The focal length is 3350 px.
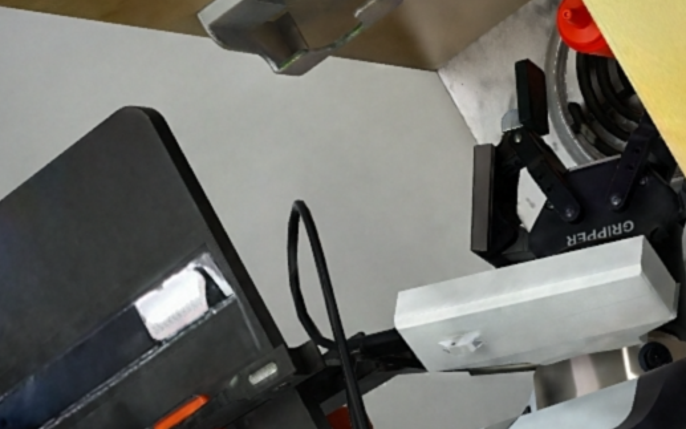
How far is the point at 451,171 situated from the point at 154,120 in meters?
0.720

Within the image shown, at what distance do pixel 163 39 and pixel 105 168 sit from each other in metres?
0.812

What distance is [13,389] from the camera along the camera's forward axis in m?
1.803

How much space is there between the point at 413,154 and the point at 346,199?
0.064m

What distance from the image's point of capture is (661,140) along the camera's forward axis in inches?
65.74

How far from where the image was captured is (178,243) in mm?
1756

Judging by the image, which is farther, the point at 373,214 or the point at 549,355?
the point at 373,214

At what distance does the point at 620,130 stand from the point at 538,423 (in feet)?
1.016

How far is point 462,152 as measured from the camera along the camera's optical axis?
8.079 ft

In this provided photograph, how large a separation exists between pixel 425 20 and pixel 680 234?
20.2 cm

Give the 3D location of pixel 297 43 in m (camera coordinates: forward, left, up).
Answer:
(1.650, 0.022, 0.084)

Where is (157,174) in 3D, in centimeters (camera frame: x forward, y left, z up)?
(176.3, 9.8, 2.1)

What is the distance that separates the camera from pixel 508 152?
1711 mm

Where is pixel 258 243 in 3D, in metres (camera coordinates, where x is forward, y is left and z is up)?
(2.539, 0.064, -0.022)

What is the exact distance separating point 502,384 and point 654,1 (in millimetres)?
1123

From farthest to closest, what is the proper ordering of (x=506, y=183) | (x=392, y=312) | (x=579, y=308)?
(x=392, y=312) → (x=506, y=183) → (x=579, y=308)

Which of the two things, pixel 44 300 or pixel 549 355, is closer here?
pixel 549 355

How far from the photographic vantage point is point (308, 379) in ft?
5.667

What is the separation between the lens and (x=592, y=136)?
1.787 m

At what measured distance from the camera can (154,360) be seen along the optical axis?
5.780 ft

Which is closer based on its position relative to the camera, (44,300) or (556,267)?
(556,267)

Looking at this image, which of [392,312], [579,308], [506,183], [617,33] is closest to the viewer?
[617,33]

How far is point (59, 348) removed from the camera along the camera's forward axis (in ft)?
5.872
